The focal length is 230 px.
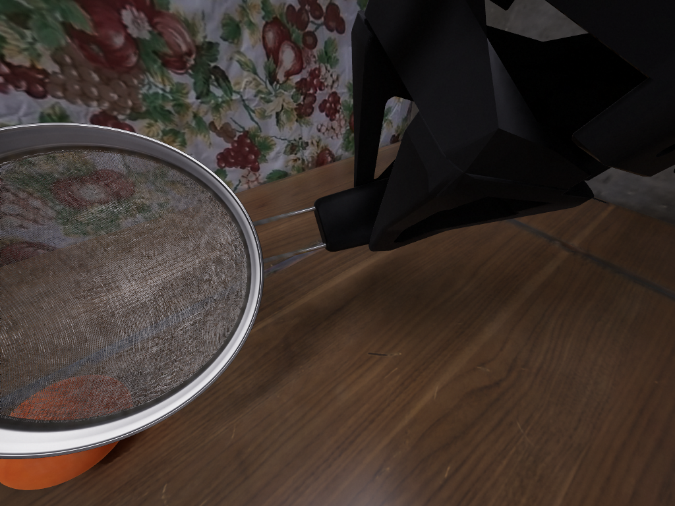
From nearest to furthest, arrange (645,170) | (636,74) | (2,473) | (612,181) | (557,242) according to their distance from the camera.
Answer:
(645,170) < (636,74) < (2,473) < (557,242) < (612,181)

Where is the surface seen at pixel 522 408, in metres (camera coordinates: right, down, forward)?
(0.183, 0.154, 0.226)

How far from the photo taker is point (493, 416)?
22.1 centimetres

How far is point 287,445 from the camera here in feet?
0.682

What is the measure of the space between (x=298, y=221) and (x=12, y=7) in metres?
0.405

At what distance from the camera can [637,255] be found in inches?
14.55

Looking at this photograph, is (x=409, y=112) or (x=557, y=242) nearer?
(x=557, y=242)

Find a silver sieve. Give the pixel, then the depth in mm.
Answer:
(334,214), 120 mm

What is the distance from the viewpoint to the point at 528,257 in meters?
0.369

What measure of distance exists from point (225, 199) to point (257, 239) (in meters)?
0.028

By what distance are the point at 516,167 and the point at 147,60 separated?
0.506 m

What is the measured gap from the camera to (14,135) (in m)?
0.096

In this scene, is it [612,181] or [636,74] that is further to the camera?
[612,181]

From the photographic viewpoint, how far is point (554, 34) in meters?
0.452

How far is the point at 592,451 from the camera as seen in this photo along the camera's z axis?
0.202 meters

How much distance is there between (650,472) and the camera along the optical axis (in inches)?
7.59

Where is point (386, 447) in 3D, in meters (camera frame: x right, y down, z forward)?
(0.044, 0.176, 0.206)

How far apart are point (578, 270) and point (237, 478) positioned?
507 millimetres
